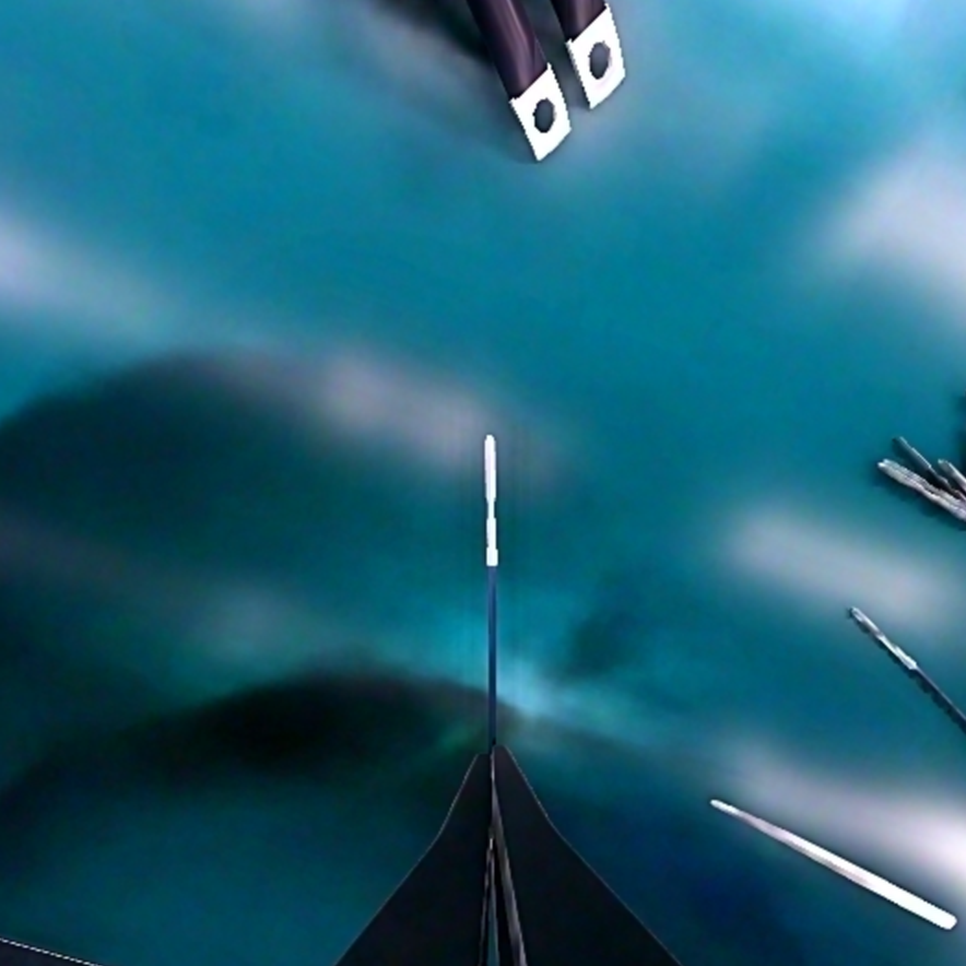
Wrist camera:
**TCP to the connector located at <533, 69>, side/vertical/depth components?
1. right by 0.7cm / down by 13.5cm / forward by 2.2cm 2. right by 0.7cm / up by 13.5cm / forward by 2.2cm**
2

